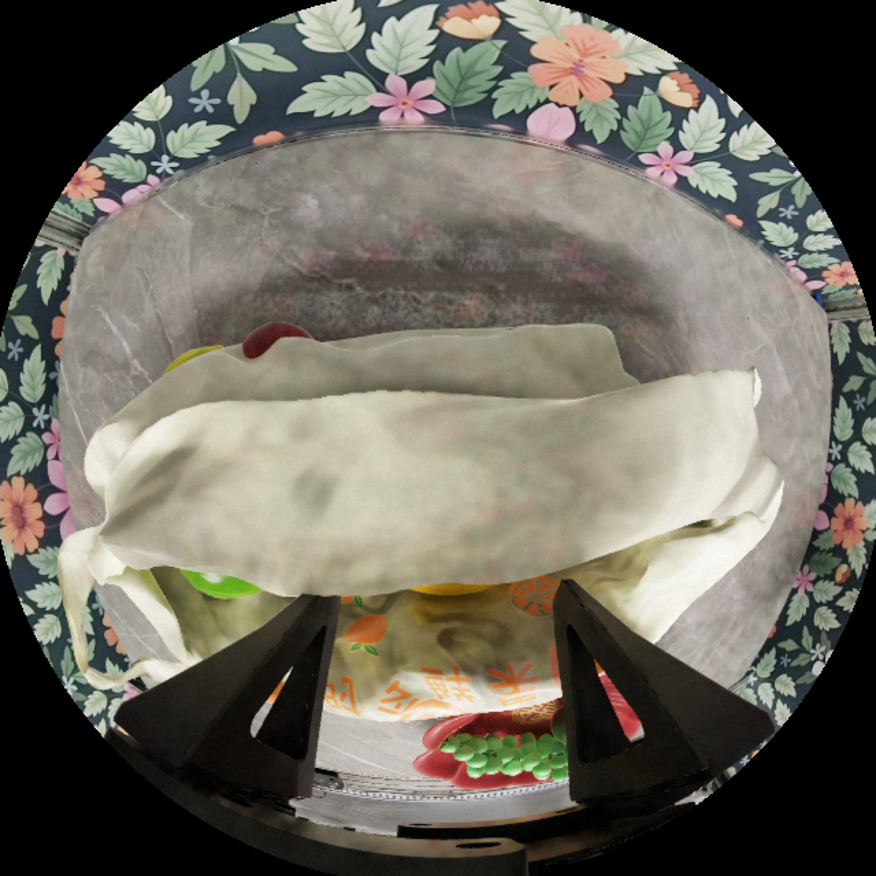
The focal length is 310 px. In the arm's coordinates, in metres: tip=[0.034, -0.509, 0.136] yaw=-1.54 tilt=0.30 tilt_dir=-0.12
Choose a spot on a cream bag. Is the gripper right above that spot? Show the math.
Cream bag: at (215, 441)
Spot straight below the gripper: (439, 534)
Error right in the image ~ -0.069 m
Error up in the image ~ 0.052 m
Image right, in the arm's axes = (cos(yaw), sin(yaw)) = (cos(-1.54), sin(-1.54)) = (0.031, -1.000)
Image up, in the arm's axes = (-sin(yaw), cos(yaw)) = (1.000, 0.031)
Move = error right * image right + error up * image up = -0.069 * (0.031, -1.000) + 0.052 * (1.000, 0.031) = (0.050, 0.071) m
Goal = tip + move = (0.034, -0.509) + (0.050, 0.071) = (0.084, -0.438) m
Distance to move = sqrt(0.050**2 + 0.071**2) = 0.087 m
Lined up (within 0.02 m)? 0.087 >= 0.02, so no
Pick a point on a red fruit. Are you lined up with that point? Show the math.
Red fruit: at (252, 351)
Spot straight below the gripper: (439, 534)
Error right in the image ~ -0.089 m
Error up in the image ~ 0.089 m
Image right, in the arm's axes = (cos(yaw), sin(yaw)) = (cos(-1.54), sin(-1.54)) = (0.031, -1.000)
Image up, in the arm's axes = (-sin(yaw), cos(yaw)) = (1.000, 0.031)
Move = error right * image right + error up * image up = -0.089 * (0.031, -1.000) + 0.089 * (1.000, 0.031) = (0.086, 0.092) m
Goal = tip + move = (0.034, -0.509) + (0.086, 0.092) = (0.120, -0.417) m
Distance to move = sqrt(0.086**2 + 0.092**2) = 0.126 m
Lined up (within 0.02 m)? 0.126 >= 0.02, so no
